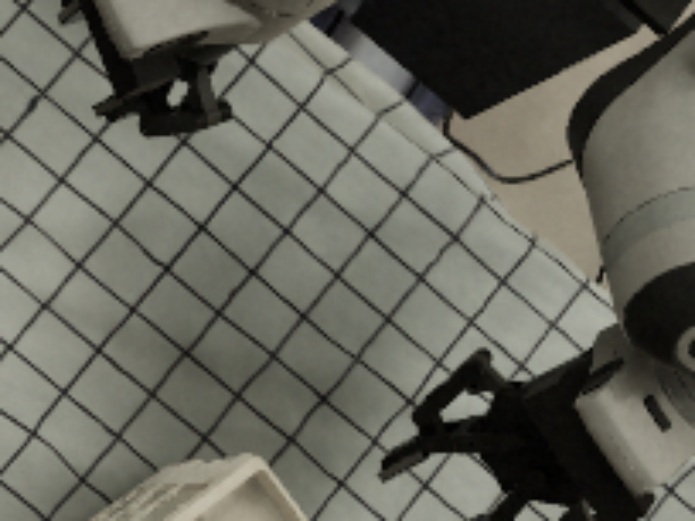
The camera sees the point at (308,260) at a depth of 1.40 m.
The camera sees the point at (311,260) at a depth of 1.40 m.
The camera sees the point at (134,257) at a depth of 1.36 m.
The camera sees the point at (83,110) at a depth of 1.36 m.
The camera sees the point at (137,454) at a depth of 1.34 m.
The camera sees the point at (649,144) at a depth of 1.07 m.
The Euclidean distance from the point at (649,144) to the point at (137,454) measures 0.45 m.
